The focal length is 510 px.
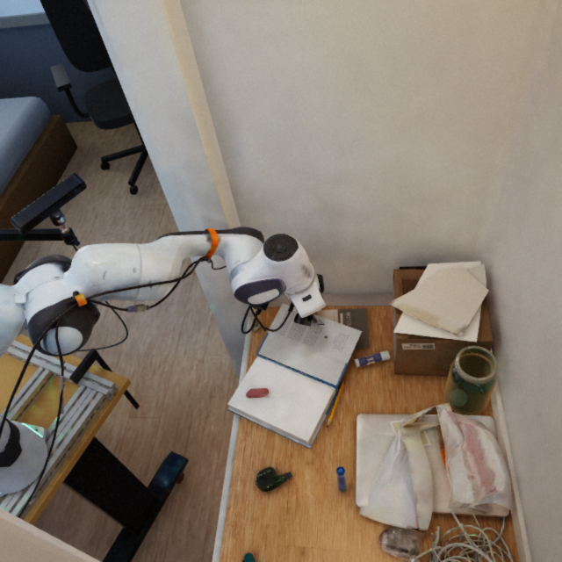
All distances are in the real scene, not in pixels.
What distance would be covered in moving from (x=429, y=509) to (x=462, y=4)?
0.944m

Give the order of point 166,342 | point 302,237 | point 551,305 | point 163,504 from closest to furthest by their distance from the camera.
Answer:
point 551,305 < point 302,237 < point 163,504 < point 166,342

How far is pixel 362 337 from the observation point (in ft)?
4.516

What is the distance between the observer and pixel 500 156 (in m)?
1.073

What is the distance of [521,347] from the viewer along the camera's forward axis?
39.91 inches

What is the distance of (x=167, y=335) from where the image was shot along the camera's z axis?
2395mm

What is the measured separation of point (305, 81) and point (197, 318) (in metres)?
1.615

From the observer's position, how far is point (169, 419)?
6.949ft

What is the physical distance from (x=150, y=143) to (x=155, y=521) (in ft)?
4.675

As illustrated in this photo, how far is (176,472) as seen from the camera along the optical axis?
1.862 meters

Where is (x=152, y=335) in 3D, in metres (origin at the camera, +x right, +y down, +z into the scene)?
(-0.603, 0.257, 2.403)

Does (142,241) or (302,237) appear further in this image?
(142,241)

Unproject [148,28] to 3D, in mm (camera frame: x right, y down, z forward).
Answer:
(-224, -427, 868)

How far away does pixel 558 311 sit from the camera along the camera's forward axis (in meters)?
0.813

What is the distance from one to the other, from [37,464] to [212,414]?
945 mm

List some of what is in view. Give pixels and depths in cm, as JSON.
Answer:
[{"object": "green glass jar", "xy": [459, 395], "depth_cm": 115.1}, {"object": "paper", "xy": [446, 291], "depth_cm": 120.9}, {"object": "open book", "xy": [306, 348], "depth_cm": 133.3}, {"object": "white bag", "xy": [464, 436], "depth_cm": 111.1}, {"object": "tangled white cables", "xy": [474, 547], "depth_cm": 99.5}]

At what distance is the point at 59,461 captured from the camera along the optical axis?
127.9cm

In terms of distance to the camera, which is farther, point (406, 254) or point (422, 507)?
point (406, 254)
